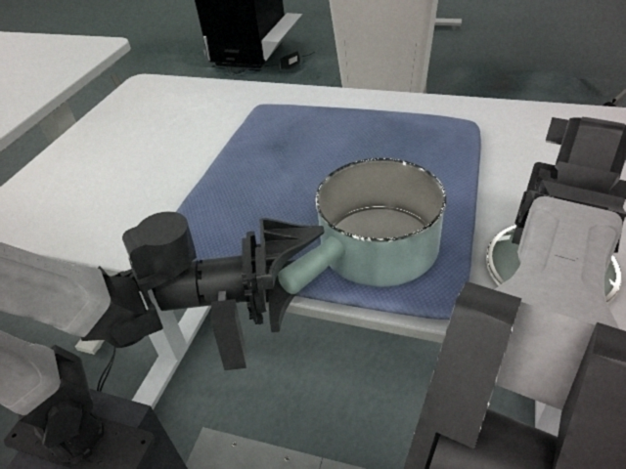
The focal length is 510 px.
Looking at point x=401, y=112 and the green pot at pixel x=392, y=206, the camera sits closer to the green pot at pixel x=392, y=206.
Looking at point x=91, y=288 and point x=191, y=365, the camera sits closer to point x=91, y=288.
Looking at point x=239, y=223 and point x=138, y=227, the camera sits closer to point x=138, y=227.
